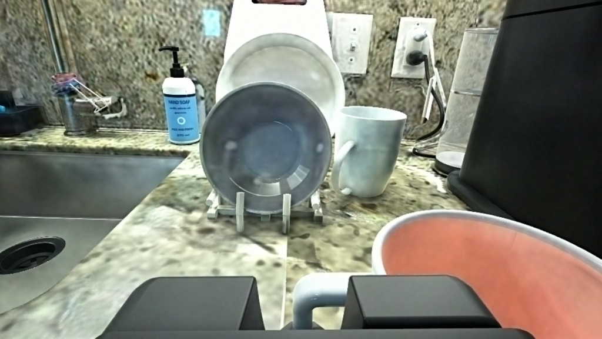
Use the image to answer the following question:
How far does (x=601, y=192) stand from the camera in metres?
0.24

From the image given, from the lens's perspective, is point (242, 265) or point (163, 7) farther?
point (163, 7)

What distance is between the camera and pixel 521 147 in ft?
1.04

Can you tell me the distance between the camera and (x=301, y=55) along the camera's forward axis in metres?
0.50

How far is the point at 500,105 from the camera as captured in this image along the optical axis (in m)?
0.35

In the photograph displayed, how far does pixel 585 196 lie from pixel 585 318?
182 mm

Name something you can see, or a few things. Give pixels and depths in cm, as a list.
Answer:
- white mug (365, 128): 35.0 cm
- dish (248, 156): 35.6 cm
- blue soap bottle (182, 130): 56.8 cm

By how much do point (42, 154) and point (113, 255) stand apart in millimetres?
429

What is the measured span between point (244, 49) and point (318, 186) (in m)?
0.30

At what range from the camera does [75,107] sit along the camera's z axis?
0.57m

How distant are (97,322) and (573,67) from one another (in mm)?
449

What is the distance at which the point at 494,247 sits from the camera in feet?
0.52

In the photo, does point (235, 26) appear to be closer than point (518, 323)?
No

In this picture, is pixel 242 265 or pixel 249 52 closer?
pixel 242 265

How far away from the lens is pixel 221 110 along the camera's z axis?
318 mm

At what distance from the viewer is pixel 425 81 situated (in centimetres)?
63.2

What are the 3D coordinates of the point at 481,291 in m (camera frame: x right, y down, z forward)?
(0.106, 0.071, 0.167)

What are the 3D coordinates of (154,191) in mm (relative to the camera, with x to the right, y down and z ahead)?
(-199, 30, 388)
